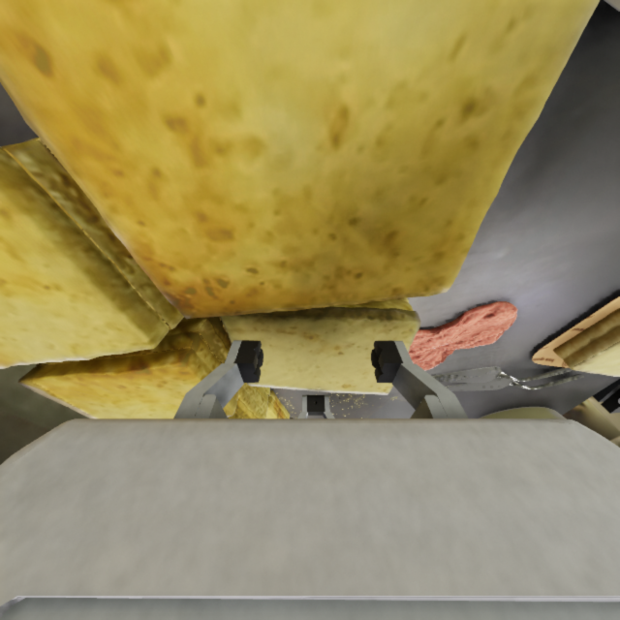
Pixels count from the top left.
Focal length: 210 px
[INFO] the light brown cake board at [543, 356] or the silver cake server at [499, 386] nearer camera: light brown cake board
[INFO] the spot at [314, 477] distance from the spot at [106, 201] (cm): 11.3
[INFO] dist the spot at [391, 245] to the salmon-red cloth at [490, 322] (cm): 28.5
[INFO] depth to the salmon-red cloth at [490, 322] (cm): 28.2
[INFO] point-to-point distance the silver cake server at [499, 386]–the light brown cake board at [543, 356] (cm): 10.2
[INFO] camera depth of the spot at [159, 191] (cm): 7.0
